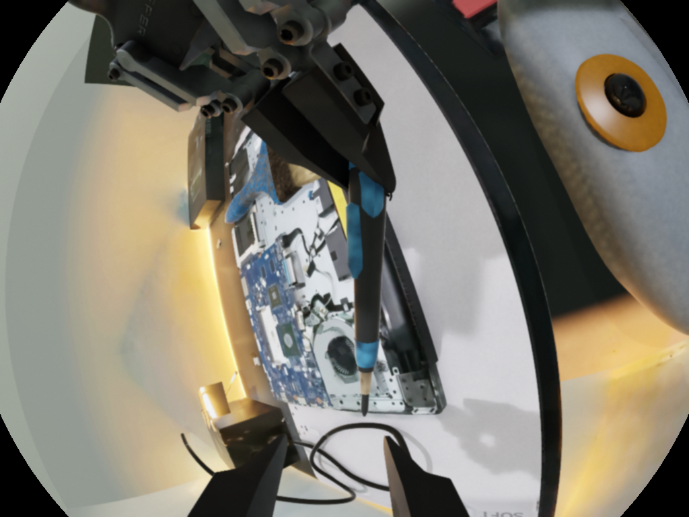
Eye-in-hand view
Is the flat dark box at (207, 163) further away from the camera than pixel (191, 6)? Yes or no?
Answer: Yes
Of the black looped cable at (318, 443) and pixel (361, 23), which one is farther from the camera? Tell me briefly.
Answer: The black looped cable at (318, 443).
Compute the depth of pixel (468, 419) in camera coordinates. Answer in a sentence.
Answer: Its depth is about 152 mm.
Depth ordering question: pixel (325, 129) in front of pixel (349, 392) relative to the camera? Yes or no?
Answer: Yes
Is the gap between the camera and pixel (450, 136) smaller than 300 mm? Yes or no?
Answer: Yes
